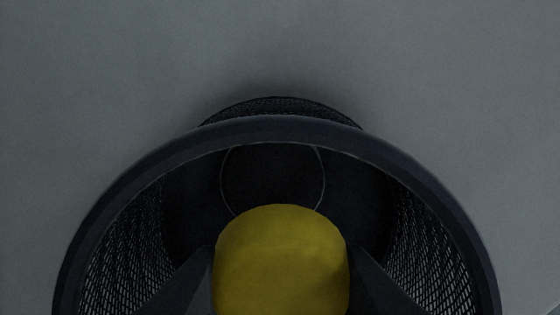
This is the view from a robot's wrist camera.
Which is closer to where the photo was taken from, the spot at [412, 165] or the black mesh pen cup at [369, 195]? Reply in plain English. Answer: Comparing how far the spot at [412, 165] and the black mesh pen cup at [369, 195] are from the camera, the nearer is the spot at [412, 165].
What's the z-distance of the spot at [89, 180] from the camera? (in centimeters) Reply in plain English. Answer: Along the camera's viewing axis, the spot at [89, 180] is 22 cm out.
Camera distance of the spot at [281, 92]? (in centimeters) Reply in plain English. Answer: The spot at [281, 92] lies at roughly 22 cm from the camera.
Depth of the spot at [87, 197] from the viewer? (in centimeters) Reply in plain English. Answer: Relative to the camera, the spot at [87, 197] sits at a depth of 23 cm.
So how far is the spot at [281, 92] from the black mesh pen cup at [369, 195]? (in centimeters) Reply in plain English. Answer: In the real scene, the spot at [281, 92] and the black mesh pen cup at [369, 195] are separated by 5 cm, point to point.
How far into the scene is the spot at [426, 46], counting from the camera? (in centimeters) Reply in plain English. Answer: From the lens, the spot at [426, 46] is about 22 cm away.
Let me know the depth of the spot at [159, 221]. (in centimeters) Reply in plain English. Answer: From where the picture was taken, the spot at [159, 221] is about 22 cm away.
